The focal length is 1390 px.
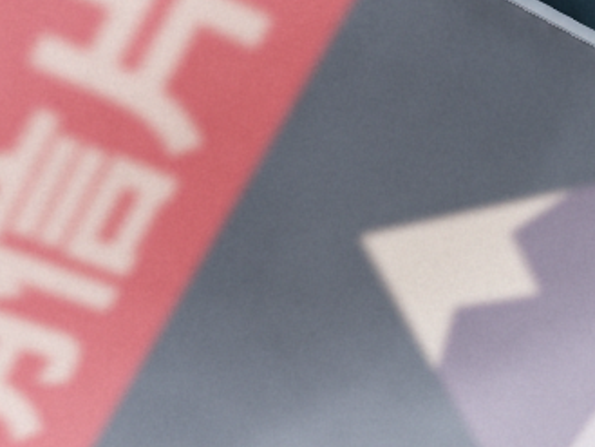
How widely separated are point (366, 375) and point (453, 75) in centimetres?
4.4

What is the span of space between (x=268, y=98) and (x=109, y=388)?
4.4cm

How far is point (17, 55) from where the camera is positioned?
0.525ft

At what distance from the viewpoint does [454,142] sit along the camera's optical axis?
17.8 cm

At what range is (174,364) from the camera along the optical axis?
18.2 cm

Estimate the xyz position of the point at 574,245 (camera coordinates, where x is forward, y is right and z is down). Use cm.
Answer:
(18.9, 3.7, 0.3)

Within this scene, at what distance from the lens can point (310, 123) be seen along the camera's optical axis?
0.564 ft

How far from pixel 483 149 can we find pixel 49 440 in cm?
6.9

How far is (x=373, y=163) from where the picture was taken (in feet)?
0.58

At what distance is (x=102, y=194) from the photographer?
0.557ft

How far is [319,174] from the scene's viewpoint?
0.17 m

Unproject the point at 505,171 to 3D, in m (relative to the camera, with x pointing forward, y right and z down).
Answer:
(0.181, 0.027, -0.007)

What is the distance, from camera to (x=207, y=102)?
168 millimetres

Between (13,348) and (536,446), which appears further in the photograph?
(536,446)

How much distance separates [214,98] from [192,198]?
0.043ft

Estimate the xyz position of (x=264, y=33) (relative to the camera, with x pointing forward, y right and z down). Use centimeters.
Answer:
(16.5, -0.4, -2.2)

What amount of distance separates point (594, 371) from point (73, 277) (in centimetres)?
7.7

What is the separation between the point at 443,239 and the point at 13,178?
0.06 m

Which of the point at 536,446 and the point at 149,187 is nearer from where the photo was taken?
the point at 149,187

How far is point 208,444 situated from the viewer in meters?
0.19
